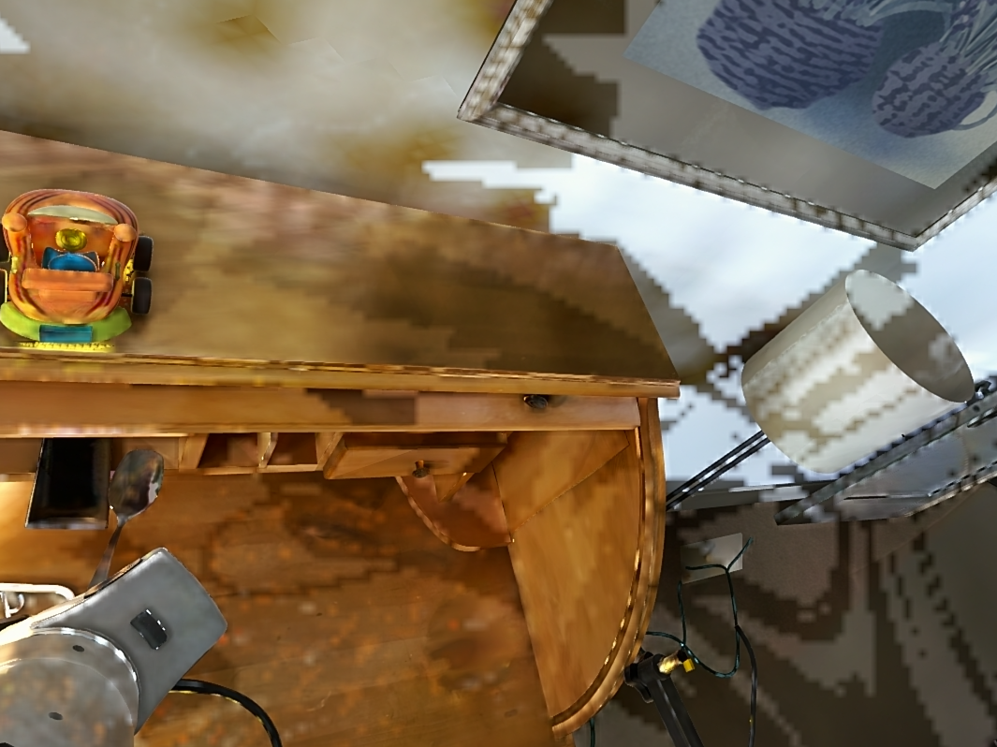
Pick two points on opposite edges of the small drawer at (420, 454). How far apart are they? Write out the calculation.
Real size ~ 21.2 cm
Endpoints: (329, 456), (497, 454)
Size in the image = sqrt((497 - 329)**2 + (456 - 454)**2) = 168 px
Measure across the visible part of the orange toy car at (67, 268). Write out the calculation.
Real size ~ 11.4 cm
Endpoints: (62, 343), (74, 191)
Size in the image = sqrt((74 - 62)**2 + (343 - 191)**2) = 152 px
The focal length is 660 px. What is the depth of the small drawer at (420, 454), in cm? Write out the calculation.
Distance from the camera = focal length * real size / size in the image = 660 * 21.2 / 168 = 83.3 cm
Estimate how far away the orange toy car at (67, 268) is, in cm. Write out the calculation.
Distance from the camera = focal length * real size / size in the image = 660 * 11.4 / 152 = 49.5 cm
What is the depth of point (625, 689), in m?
1.780
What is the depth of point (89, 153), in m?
0.573
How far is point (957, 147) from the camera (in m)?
0.965
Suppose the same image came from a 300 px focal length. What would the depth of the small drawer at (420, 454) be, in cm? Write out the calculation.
Distance from the camera = focal length * real size / size in the image = 300 * 21.2 / 168 = 37.9 cm
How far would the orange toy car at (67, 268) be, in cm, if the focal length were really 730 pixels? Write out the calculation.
Distance from the camera = focal length * real size / size in the image = 730 * 11.4 / 152 = 54.8 cm
